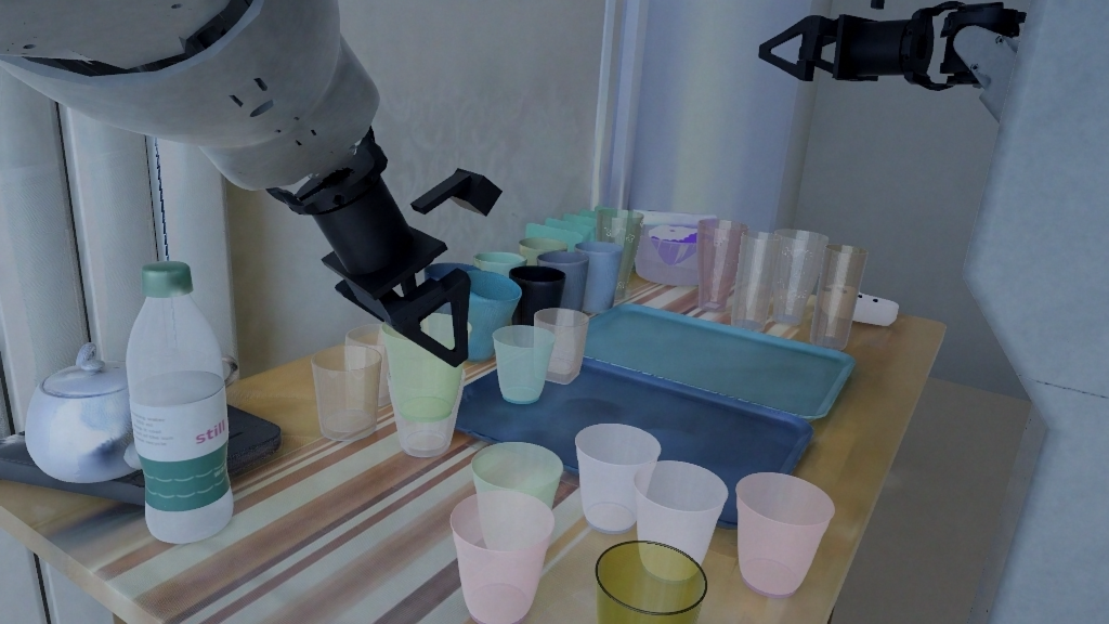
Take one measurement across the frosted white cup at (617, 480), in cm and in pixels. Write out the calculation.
Actual size ~ 9.6 cm
Edge pixels: (617, 423), (617, 534)
Size in the image = 534 - 423 = 111 px
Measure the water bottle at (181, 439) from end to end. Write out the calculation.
Actual size ~ 19.6 cm
Edge pixels: (168, 298), (191, 542)
Size in the image = sqrt((191 - 168)**2 + (542 - 298)**2) = 245 px
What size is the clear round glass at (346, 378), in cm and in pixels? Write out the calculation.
Actual size ~ 10.2 cm
Edge pixels: (346, 345), (346, 440)
Size in the image = 440 - 345 = 95 px
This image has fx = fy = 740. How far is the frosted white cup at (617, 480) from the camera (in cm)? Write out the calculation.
Distance from the camera = focal length * actual size / size in the image = 740 * 9.6 / 111 = 64.0 cm
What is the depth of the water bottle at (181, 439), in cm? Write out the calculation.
Distance from the camera = focal length * actual size / size in the image = 740 * 19.6 / 245 = 59.2 cm
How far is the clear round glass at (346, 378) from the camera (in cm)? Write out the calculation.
Distance from the camera = focal length * actual size / size in the image = 740 * 10.2 / 95 = 79.5 cm
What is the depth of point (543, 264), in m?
1.094
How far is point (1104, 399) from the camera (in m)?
0.394
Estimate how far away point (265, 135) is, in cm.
29.4
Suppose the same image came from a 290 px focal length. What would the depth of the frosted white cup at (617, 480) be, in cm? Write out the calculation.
Distance from the camera = focal length * actual size / size in the image = 290 * 9.6 / 111 = 25.1 cm
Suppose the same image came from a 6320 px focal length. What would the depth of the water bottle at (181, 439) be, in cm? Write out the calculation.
Distance from the camera = focal length * actual size / size in the image = 6320 * 19.6 / 245 = 505.6 cm
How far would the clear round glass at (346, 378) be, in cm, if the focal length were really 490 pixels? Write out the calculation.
Distance from the camera = focal length * actual size / size in the image = 490 * 10.2 / 95 = 52.6 cm
